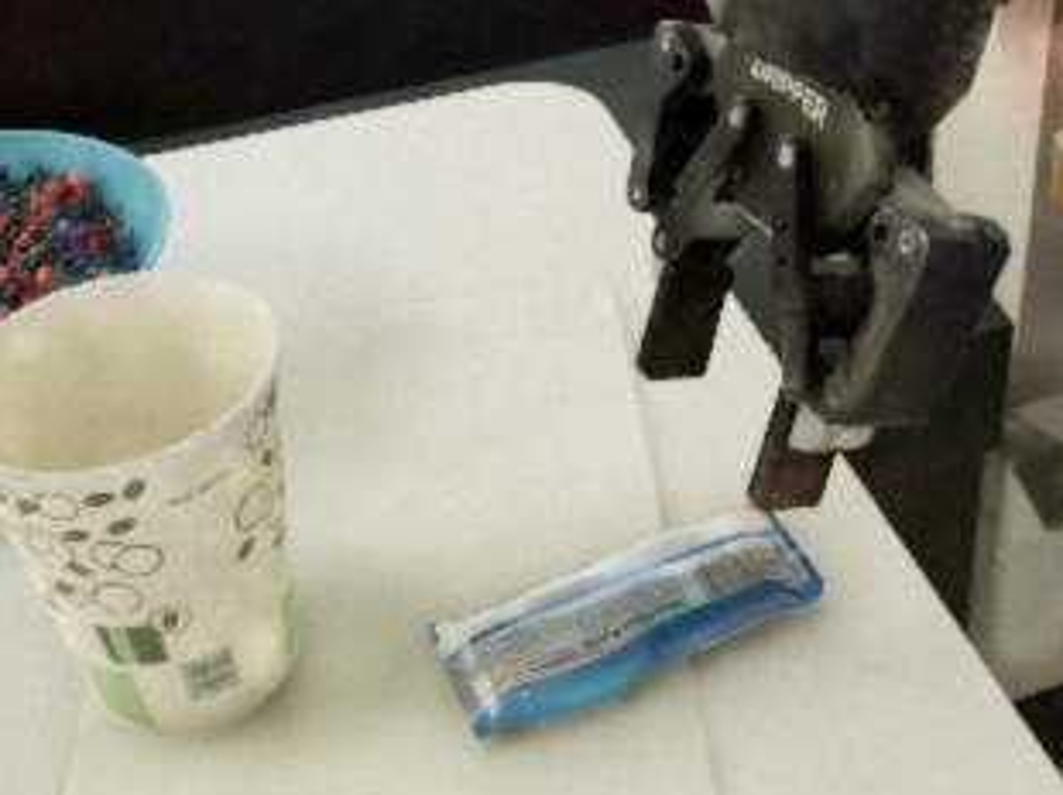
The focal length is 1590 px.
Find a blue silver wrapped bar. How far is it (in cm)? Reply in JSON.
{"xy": [697, 584], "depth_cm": 48.9}
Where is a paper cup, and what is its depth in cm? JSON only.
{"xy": [118, 481], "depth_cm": 39.6}
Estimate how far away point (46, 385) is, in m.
0.459
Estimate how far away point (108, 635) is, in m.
0.433
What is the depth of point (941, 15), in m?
0.383
